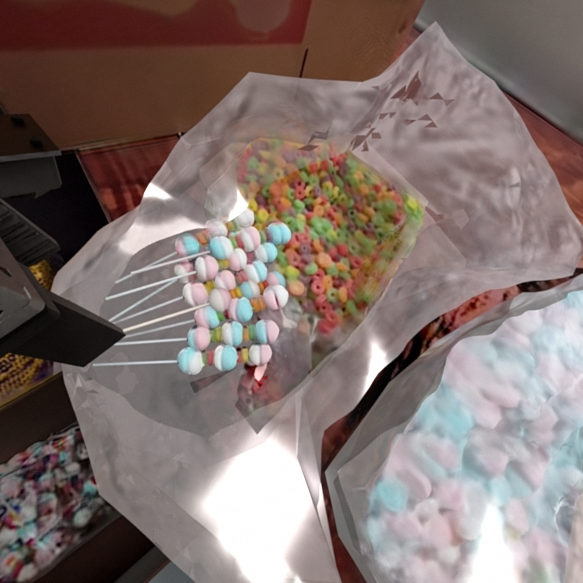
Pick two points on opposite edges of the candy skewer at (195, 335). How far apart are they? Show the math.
Real size ~ 2.7 cm
Edge pixels: (194, 324), (197, 349)
Apparent size = sqrt((197 - 194)**2 + (349 - 324)**2) = 25 px
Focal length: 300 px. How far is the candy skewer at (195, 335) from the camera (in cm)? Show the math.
Depth = focal length * real size / apparent size = 300 * 2.7 / 25 = 32.4 cm
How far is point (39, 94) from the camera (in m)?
0.391
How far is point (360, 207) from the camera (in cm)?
45.8
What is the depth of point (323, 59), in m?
0.574
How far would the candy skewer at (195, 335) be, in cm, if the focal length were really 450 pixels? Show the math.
Depth = focal length * real size / apparent size = 450 * 2.7 / 25 = 48.6 cm
